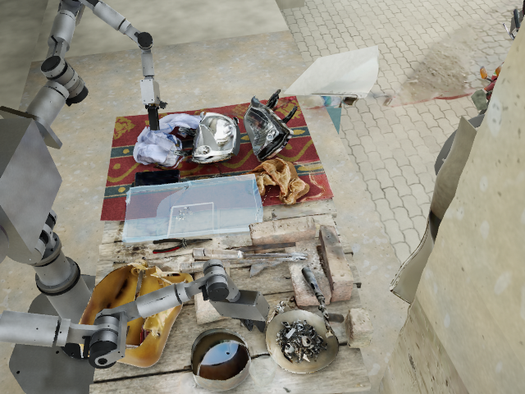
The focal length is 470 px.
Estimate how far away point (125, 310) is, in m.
1.12
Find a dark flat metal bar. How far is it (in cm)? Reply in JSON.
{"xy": [269, 246], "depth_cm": 151.0}
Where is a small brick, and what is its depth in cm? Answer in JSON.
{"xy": [360, 324], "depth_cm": 126.6}
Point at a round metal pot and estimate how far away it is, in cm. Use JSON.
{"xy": [225, 350], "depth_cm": 130.2}
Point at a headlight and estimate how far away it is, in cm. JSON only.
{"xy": [222, 128], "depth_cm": 187.7}
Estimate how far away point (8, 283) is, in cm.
245.3
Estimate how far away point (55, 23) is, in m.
1.53
